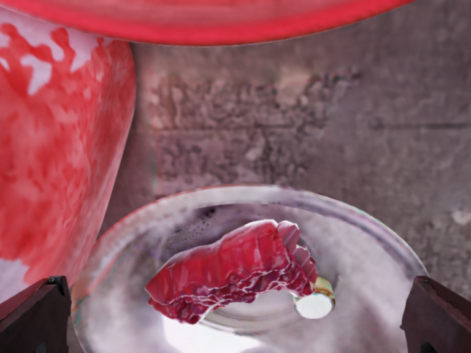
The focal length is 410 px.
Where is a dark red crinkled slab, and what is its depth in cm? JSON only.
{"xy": [218, 274], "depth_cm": 38.3}
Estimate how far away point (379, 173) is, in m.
0.402
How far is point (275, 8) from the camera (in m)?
0.172
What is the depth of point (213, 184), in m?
0.413
